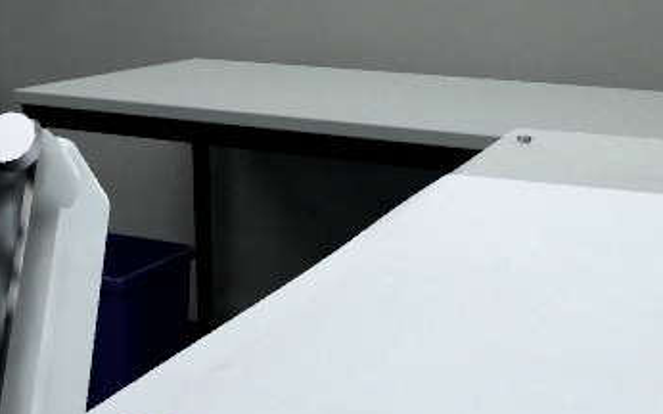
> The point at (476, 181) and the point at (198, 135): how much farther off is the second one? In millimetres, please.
around 1319mm
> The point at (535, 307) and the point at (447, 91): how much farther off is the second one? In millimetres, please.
around 1686mm
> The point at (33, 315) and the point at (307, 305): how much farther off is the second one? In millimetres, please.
around 262mm
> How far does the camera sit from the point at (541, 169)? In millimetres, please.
around 523mm
